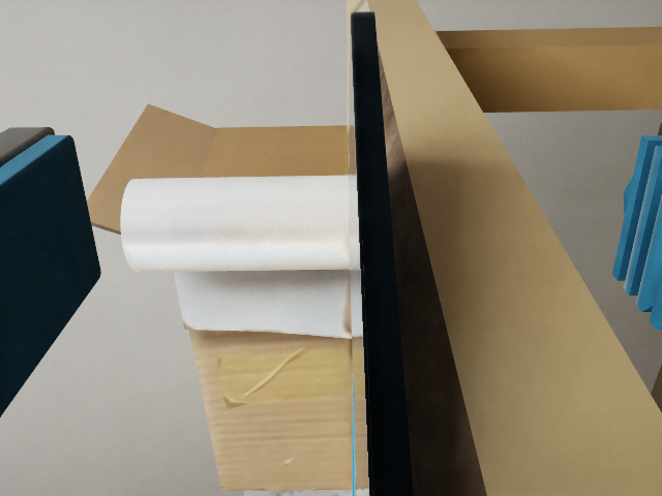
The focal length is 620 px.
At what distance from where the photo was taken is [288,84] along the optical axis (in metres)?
1.221

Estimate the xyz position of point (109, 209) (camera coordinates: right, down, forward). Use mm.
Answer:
(-130, -23, 365)

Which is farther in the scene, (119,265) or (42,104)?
(119,265)

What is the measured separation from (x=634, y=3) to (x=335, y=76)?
56.1 cm

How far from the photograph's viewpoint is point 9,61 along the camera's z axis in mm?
1198

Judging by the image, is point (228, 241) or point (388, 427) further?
point (228, 241)

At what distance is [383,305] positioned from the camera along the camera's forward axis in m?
0.083

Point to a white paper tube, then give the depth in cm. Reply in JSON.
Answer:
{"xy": [303, 206], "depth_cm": 28.7}

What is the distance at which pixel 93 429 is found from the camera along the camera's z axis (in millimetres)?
1776

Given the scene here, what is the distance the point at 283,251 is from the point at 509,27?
102.5 cm

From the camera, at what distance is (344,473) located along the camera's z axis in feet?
1.567

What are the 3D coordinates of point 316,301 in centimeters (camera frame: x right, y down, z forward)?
(-0.9, 3.1, 36.0)

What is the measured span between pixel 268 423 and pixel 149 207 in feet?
0.707

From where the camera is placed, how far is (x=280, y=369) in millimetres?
413

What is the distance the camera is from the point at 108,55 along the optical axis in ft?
3.907

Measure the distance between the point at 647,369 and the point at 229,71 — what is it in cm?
129.7

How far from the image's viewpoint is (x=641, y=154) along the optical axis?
7.9 cm

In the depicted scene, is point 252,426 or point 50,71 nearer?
point 252,426

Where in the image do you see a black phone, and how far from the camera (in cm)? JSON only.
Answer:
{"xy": [371, 392], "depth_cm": 7.6}
